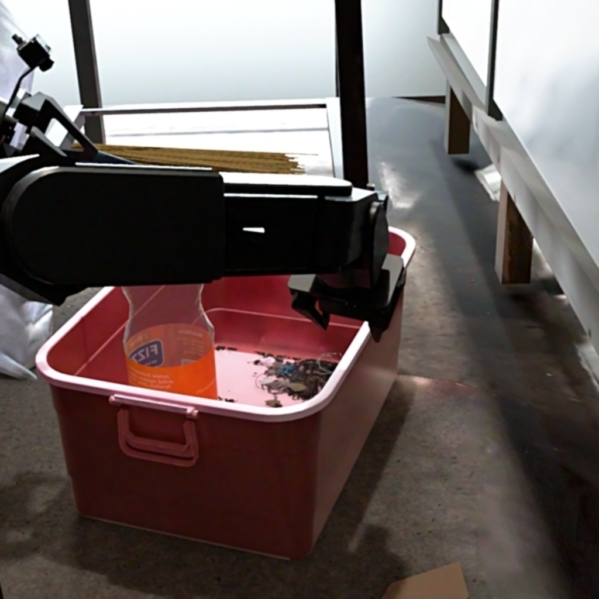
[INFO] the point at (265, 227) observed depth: 835 millimeters.
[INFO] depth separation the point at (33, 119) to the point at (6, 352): 453 millimeters.
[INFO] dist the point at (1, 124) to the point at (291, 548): 540 millimeters.
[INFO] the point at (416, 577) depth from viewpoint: 1118 millimeters.
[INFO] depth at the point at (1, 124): 1032 millimeters.
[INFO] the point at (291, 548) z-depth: 1135 millimeters.
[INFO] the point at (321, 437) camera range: 1088 millimeters.
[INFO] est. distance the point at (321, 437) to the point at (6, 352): 639 millimeters.
